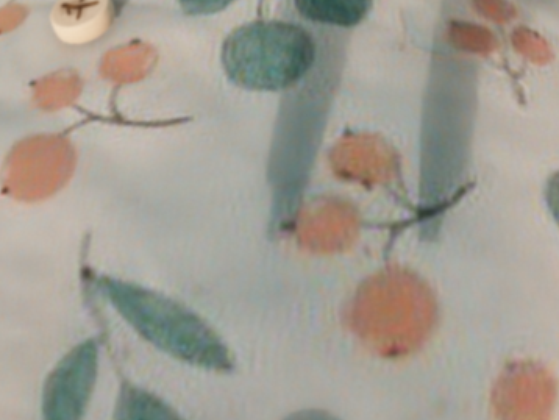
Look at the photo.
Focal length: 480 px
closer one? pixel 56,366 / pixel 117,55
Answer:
Pixel 56,366.
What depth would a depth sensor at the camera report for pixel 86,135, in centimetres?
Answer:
About 15.2 cm.
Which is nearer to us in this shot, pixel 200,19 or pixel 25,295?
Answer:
Pixel 25,295.
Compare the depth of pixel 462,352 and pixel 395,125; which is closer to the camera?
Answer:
Pixel 462,352.
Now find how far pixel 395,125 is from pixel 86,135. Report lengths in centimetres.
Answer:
About 10.3 cm.
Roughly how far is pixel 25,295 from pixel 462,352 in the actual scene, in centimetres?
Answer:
About 13.0 cm.
